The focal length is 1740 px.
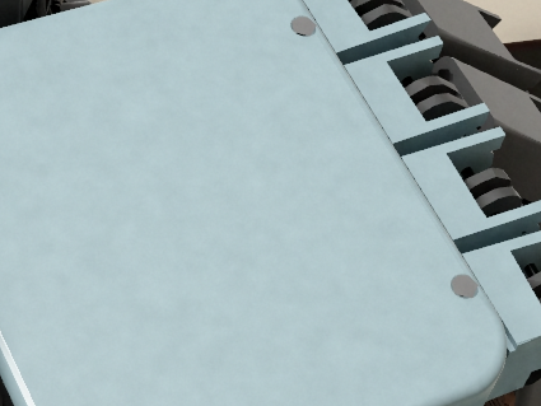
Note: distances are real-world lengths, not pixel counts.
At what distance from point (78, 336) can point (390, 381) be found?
5.6 cm

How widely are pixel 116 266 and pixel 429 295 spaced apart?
58 mm

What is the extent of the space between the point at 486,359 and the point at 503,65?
0.102m

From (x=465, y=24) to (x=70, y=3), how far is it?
8.9cm

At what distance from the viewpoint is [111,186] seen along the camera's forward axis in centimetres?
32.7

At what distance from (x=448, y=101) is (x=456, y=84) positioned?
0.012 m

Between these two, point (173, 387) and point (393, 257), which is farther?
point (393, 257)

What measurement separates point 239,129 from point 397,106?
0.034 metres

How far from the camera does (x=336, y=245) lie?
0.327 meters

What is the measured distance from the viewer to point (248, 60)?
349 mm

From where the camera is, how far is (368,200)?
33.4 cm

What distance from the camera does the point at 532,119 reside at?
1.275ft

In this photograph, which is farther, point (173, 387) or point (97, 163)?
point (97, 163)

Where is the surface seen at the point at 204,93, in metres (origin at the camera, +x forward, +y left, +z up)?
(0.343, 0.013, 0.021)

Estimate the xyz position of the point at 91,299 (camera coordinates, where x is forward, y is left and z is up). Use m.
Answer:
(0.312, 0.032, -0.017)

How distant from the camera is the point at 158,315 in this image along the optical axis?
31.2 centimetres

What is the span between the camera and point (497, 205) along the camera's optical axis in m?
0.347

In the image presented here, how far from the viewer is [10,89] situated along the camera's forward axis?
0.336 meters

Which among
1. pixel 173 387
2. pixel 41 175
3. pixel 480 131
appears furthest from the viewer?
pixel 480 131

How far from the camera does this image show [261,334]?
1.028ft

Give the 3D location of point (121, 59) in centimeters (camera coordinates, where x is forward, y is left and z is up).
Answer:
(34.5, 2.9, 2.8)

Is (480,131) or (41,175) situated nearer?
(41,175)

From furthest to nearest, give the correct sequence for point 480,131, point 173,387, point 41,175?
point 480,131, point 41,175, point 173,387
